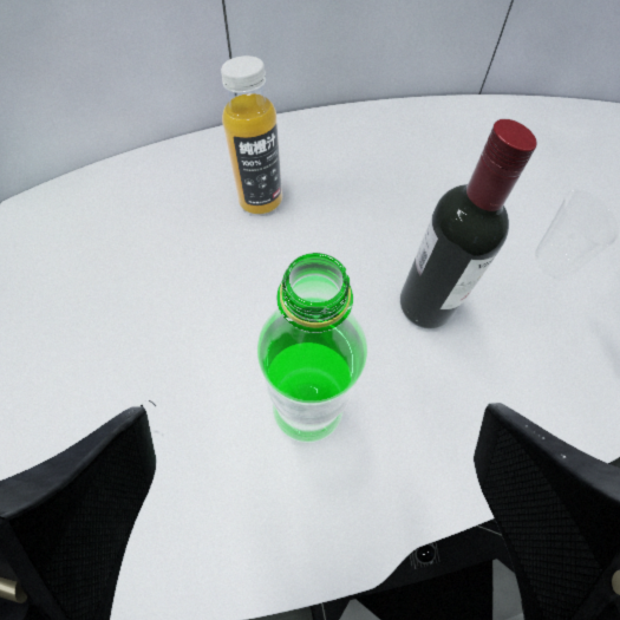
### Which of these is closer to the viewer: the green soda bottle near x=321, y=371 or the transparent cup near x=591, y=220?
The green soda bottle

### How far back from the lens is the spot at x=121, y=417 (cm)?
About 10.6 centimetres

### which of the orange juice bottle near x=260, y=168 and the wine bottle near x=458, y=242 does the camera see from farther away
The orange juice bottle

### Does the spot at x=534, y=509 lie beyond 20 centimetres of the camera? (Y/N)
N

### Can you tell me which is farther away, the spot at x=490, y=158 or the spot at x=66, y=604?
The spot at x=490, y=158

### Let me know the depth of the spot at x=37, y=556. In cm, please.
About 5.5 centimetres

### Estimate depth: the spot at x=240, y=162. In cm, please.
About 41.4 centimetres

